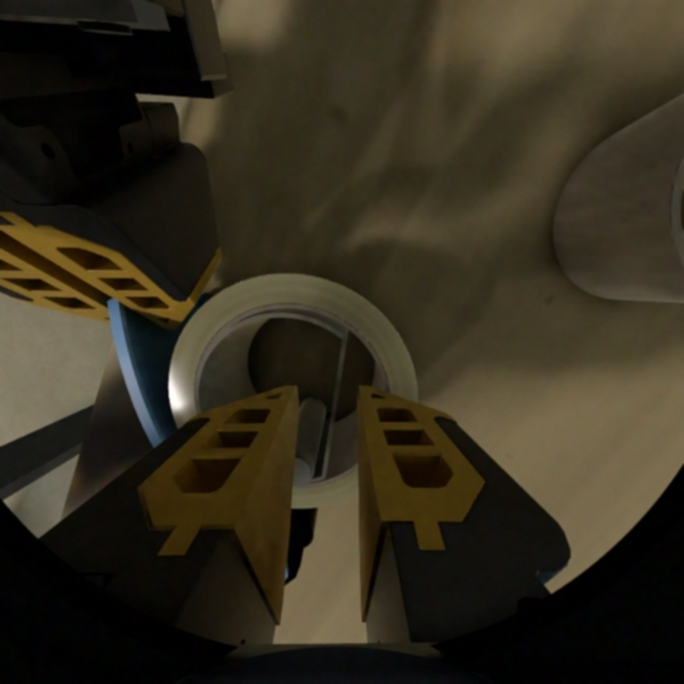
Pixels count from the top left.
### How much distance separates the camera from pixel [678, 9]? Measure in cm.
Close to 10.6 cm.

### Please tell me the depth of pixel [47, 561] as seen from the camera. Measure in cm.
Looks like 1.0 cm.

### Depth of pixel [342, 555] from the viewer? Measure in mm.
Around 179 mm.

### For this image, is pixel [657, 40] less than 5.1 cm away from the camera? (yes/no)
no

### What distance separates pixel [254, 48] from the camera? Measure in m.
Its depth is about 0.115 m.

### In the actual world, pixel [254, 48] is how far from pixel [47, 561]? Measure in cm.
Around 18.3 cm.

